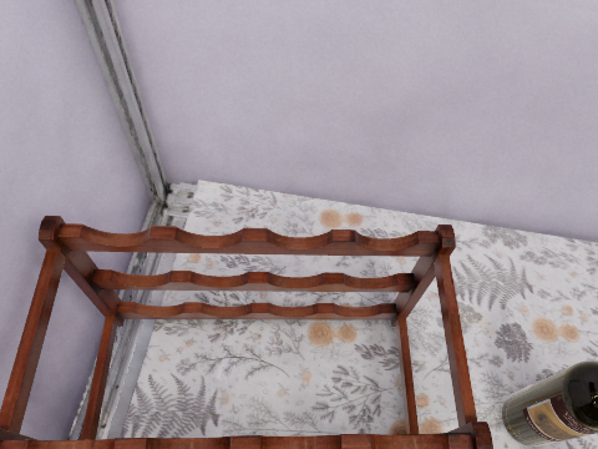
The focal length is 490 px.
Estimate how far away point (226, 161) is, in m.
0.82
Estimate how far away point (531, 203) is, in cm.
83.6
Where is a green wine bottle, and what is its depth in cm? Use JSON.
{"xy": [572, 414], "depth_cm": 54.8}
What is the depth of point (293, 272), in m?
0.79
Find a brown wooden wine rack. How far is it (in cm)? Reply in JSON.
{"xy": [432, 263], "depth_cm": 56.5}
